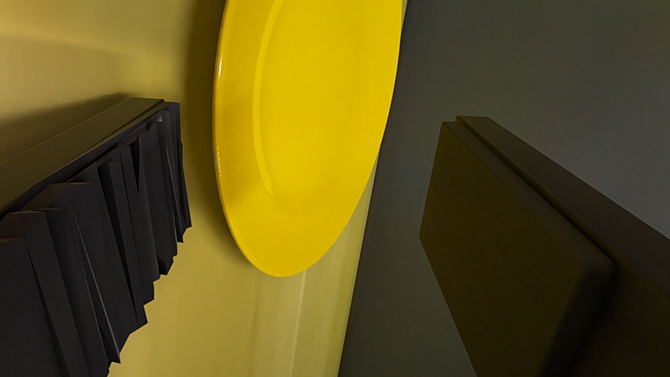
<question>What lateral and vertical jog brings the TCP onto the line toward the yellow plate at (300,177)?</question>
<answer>0.4 centimeters to the left / 3.2 centimeters down</answer>
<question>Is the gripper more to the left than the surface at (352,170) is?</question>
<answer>yes</answer>
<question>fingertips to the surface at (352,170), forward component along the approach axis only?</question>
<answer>about 10.6 centimeters</answer>
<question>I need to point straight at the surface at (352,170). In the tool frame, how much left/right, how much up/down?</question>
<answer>2.0 centimeters to the right / 4.6 centimeters down</answer>
